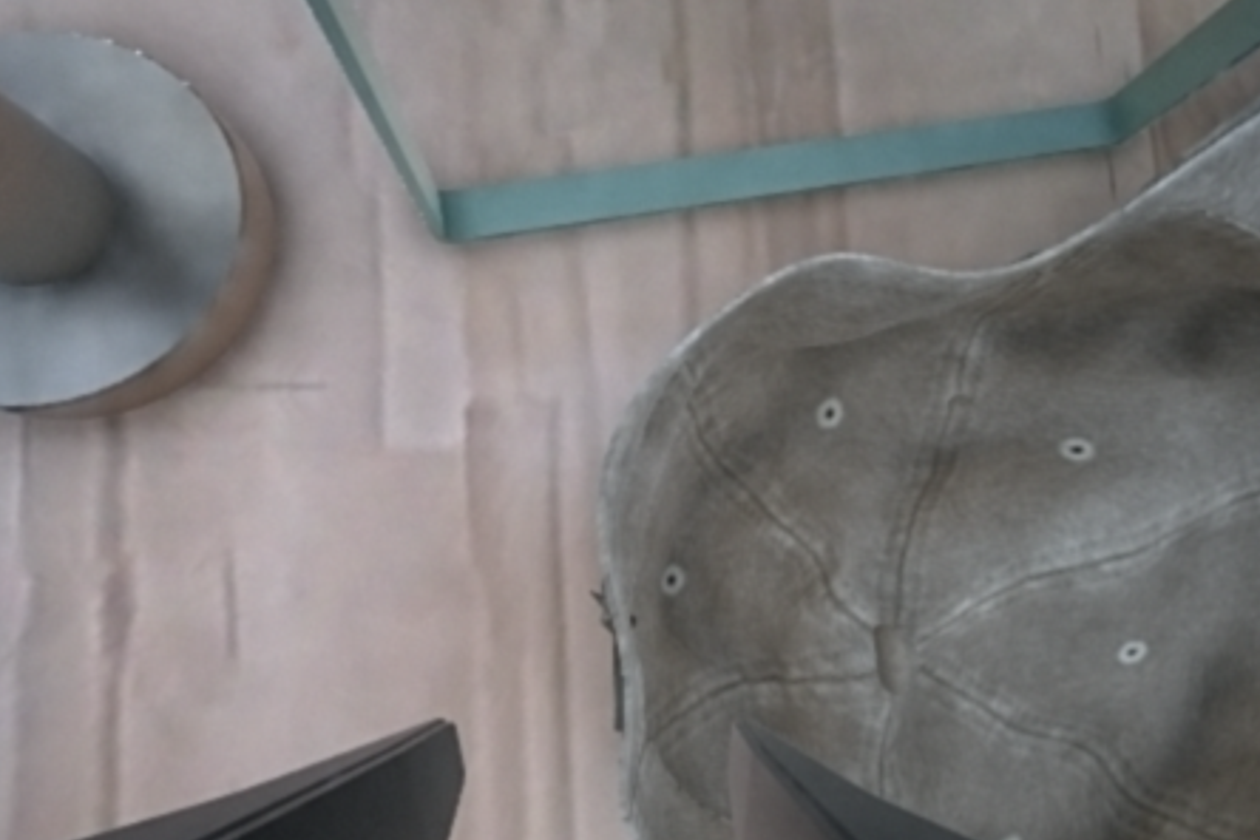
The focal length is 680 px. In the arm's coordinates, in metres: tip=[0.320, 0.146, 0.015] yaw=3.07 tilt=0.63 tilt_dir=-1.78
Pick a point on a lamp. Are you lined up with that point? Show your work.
Lamp: pixel (1, 217)
Going straight down, the gripper lands at: (591, 631)
Offset right in the picture ~ -0.127 m
Offset up in the picture ~ 0.094 m
Picture right, in the arm's axes = (cos(yaw), sin(yaw)) = (cos(3.07), sin(3.07)) = (-0.997, 0.072)
Picture up, in the arm's axes = (-sin(yaw), cos(yaw)) = (-0.072, -0.997)
Move = offset right * picture right + offset up * picture up = -0.127 * (-0.997, 0.072) + 0.094 * (-0.072, -0.997) = (0.120, -0.103) m
Target = tip + move = (0.320, 0.146) + (0.120, -0.103) = (0.440, 0.043) m
Length of the move = sqrt(0.120**2 + (-0.103)**2) = 0.158 m
Lined up (within 0.02 m)? 0.158 >= 0.02, so no
